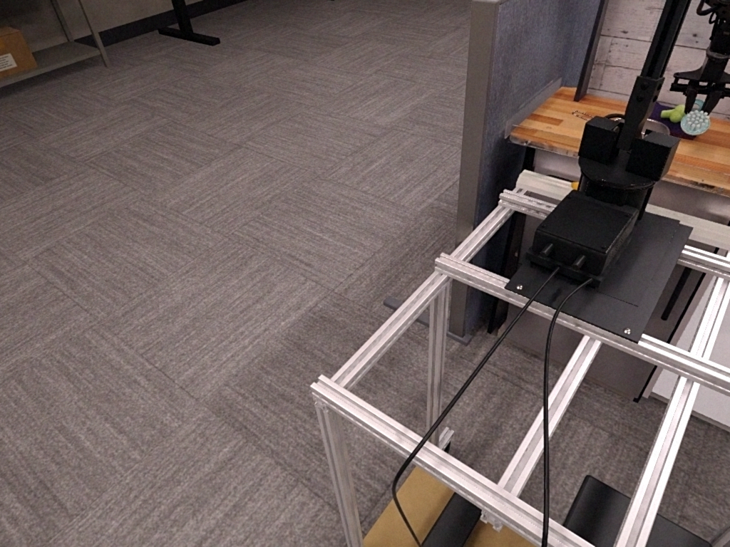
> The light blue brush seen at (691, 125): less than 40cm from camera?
no
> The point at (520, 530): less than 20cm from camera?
no
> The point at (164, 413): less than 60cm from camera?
no
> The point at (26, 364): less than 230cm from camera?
yes
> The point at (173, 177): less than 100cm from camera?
no
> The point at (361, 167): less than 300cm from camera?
yes
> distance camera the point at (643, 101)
About 59.4cm from the camera.
